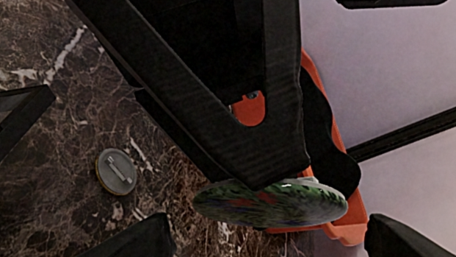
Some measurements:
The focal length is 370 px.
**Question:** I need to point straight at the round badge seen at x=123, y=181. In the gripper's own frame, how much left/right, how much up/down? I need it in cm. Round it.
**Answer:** 14 left, 10 down

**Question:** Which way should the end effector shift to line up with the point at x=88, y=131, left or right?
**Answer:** left

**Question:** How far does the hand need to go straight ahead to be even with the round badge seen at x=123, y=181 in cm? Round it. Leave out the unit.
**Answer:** 20

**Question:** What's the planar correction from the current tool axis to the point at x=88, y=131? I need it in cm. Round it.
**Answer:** 17 left, 5 down

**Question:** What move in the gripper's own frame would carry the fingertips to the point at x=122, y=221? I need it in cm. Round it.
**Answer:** 13 left, 12 down, 18 forward

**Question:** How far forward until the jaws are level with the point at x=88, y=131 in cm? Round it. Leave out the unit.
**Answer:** 21

